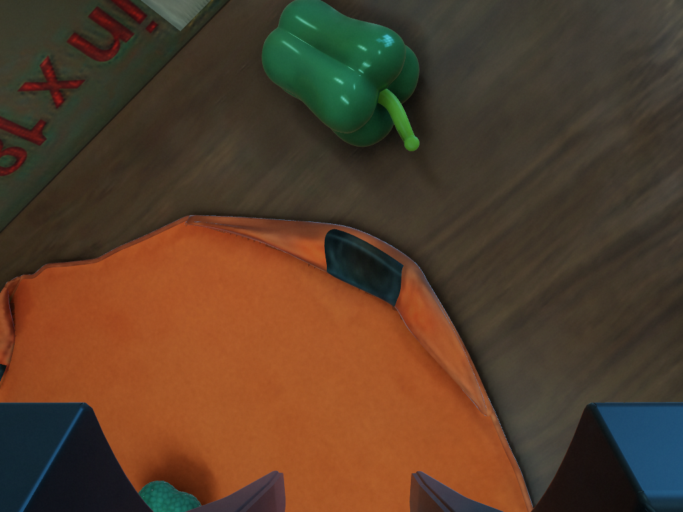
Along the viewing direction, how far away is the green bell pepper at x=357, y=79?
23.1 cm
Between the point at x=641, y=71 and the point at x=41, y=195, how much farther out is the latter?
8.7 cm
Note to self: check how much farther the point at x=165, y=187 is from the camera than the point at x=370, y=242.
4.2 cm
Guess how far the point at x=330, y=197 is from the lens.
27.7 cm
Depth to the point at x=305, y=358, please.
27.4 cm
